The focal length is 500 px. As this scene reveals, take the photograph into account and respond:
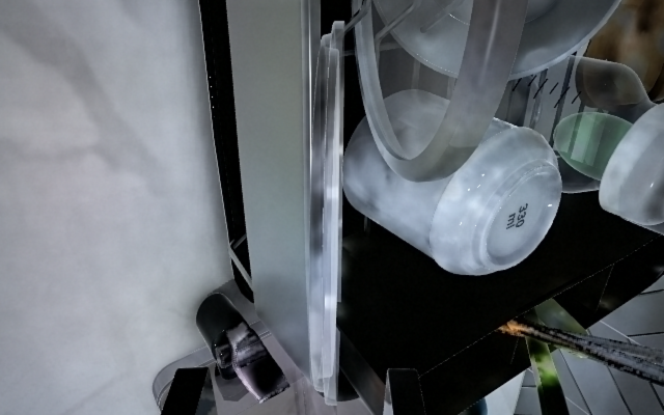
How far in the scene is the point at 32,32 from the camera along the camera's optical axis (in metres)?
0.227

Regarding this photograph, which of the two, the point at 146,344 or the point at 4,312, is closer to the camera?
the point at 4,312

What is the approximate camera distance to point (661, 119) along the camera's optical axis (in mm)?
245

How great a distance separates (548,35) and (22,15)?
0.245m

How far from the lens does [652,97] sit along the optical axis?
0.315 m

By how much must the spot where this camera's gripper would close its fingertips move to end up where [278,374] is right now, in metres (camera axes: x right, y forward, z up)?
(-0.024, 0.180, -0.056)

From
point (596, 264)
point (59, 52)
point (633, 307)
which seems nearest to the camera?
point (59, 52)

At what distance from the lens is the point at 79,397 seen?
0.323 meters

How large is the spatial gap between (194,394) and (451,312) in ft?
0.593

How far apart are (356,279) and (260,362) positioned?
84 mm

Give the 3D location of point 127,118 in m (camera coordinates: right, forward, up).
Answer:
(-0.109, 0.267, 0.047)

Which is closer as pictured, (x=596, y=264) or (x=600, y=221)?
(x=596, y=264)

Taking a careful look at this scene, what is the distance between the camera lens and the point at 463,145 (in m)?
0.148

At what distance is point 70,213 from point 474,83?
229 mm

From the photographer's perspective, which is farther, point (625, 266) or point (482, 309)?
point (625, 266)

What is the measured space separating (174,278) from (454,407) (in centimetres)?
18.8

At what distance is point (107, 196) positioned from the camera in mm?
278

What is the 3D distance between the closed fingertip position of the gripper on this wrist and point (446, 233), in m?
0.128

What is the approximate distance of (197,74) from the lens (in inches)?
10.97

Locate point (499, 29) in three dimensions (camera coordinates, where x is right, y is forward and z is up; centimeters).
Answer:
(4.0, 12.0, 4.2)

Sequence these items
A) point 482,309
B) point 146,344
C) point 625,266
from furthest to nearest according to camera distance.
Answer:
1. point 625,266
2. point 146,344
3. point 482,309

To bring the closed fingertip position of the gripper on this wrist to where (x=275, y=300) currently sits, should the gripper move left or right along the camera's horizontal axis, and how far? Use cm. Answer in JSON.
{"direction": "left", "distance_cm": 2.0}

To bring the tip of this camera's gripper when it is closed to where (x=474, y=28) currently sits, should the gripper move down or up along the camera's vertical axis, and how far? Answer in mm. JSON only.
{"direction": "up", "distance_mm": 88}

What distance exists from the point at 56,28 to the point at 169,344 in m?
0.212

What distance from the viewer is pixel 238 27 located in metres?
0.202

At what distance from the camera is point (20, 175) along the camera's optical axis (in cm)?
24.9

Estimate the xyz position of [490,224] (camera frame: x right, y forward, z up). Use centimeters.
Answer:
(7.1, 22.4, -0.8)
